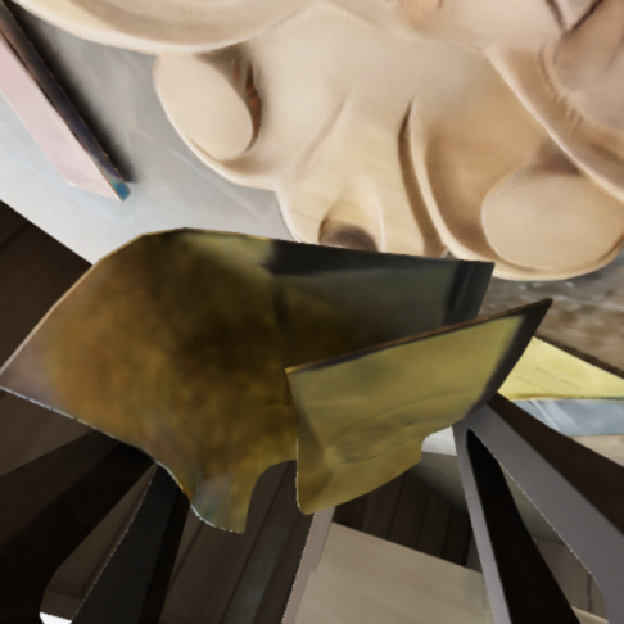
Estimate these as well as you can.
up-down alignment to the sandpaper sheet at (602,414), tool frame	down by 80 millimetres
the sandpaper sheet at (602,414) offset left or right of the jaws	right by 137 millimetres
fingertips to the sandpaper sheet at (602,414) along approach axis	70 millimetres
